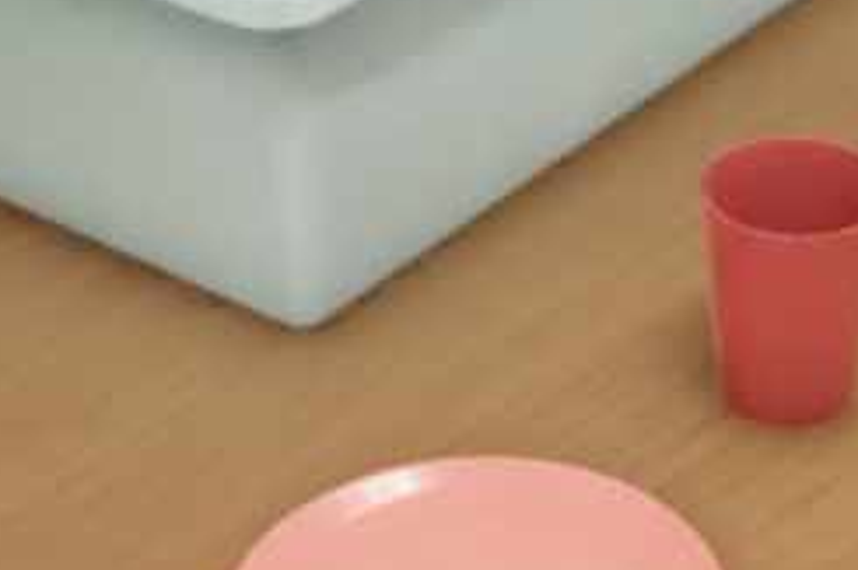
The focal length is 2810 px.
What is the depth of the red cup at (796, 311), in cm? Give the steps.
True size ≈ 6.4 cm
Edges: (796, 137), (796, 425)
Size in the image = 425 - 137 = 288 px
Depth = focal length * true size / size in the image = 2810 * 6.4 / 288 = 62.4 cm
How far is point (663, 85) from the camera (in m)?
0.736
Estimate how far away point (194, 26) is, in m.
0.605
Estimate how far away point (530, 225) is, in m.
0.684
